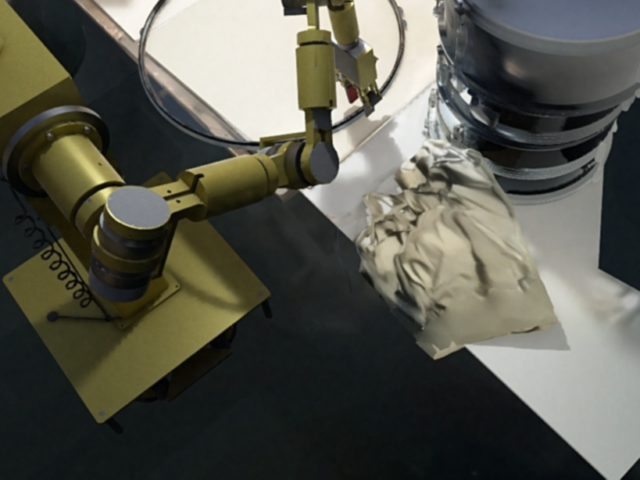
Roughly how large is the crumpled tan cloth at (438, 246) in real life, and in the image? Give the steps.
True size: about 38.1 cm
Endpoints: (404, 162), (478, 342)
Size in the image = sqrt((478 - 404)^2 + (342 - 162)^2) = 195 px
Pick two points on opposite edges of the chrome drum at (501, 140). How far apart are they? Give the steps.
True size: about 36.2 cm
Endpoints: (427, 116), (601, 174)
Size in the image = sqrt((601 - 427)^2 + (174 - 116)^2) = 183 px
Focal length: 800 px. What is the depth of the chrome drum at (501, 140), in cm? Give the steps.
Depth = focal length * true size / size in the image = 800 * 36.2 / 183 = 158.3 cm
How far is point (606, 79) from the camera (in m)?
1.232
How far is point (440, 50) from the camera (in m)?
1.396
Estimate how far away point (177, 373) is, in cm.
204.0
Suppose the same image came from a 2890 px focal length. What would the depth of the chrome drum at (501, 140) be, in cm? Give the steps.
Depth = focal length * true size / size in the image = 2890 * 36.2 / 183 = 571.7 cm
